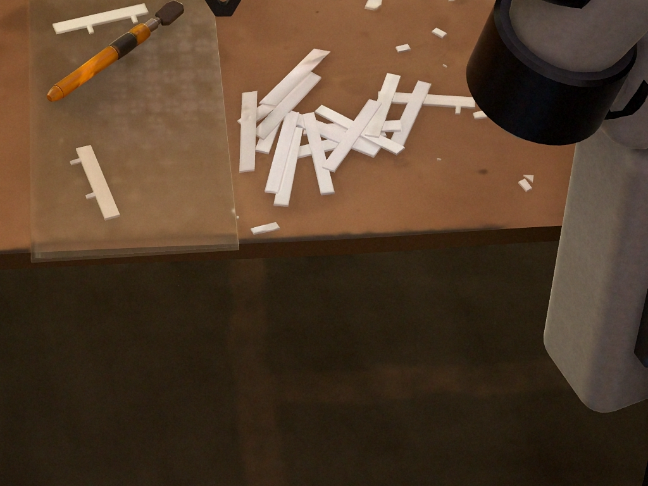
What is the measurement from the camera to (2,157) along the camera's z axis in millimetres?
1872

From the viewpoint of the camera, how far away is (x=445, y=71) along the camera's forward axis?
6.437ft

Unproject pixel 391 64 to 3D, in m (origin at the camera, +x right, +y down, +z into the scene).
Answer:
(0.060, -0.158, 1.966)

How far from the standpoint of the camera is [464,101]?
1.933 meters

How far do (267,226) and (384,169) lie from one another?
12.1 cm

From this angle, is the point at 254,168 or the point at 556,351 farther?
the point at 254,168

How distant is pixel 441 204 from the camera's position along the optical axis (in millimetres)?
1853

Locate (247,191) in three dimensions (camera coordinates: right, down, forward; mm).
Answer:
(-64, -43, 1856)

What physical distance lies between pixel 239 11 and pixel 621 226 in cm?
58.0

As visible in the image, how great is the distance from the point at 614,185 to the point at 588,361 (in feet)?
0.600

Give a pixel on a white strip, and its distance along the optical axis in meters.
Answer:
(94, 166), 1.858 meters

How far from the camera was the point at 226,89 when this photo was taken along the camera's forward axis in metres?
1.937

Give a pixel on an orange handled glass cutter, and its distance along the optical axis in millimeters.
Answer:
(121, 47), 1942 millimeters

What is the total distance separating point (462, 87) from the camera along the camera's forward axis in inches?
76.76

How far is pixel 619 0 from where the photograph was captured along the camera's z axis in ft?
4.311

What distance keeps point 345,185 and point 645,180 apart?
41.6 centimetres

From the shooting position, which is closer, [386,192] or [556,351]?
[556,351]

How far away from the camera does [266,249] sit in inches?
71.81

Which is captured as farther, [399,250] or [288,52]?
[288,52]
